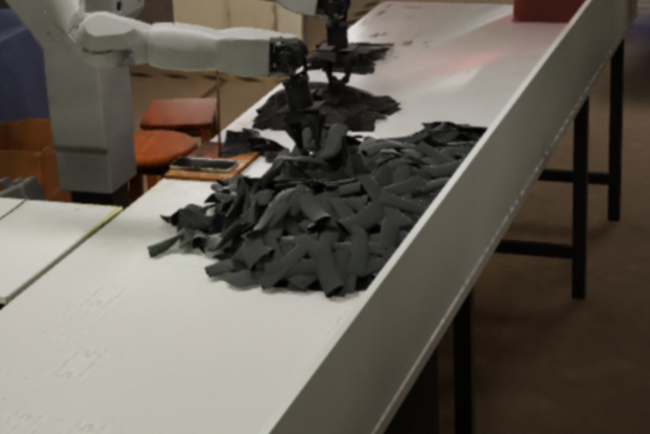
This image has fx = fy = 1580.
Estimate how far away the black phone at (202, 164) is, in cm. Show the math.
Actual size: about 17.1 cm
Edges: (171, 163), (237, 167)
Size in pixels = sqrt((237 - 171)^2 + (167 - 163)^2) = 66 px
Depth = focal length * actual size / size in pixels = 1580 * 17.1 / 66 = 409.4 cm
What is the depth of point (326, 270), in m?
3.253
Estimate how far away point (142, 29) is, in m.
3.553
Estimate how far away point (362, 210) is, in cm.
339.9
